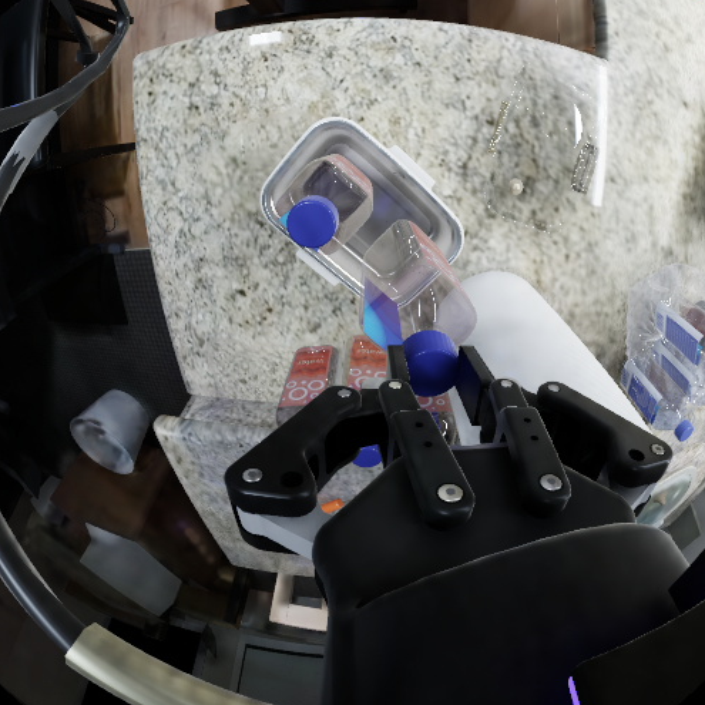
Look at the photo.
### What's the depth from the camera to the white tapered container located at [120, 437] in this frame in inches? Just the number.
62.5

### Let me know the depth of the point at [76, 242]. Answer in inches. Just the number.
49.2

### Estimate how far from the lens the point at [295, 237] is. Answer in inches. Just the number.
7.9

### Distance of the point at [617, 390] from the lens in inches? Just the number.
8.2

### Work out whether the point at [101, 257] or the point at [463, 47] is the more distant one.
point at [101, 257]

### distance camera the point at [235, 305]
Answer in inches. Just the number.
17.0

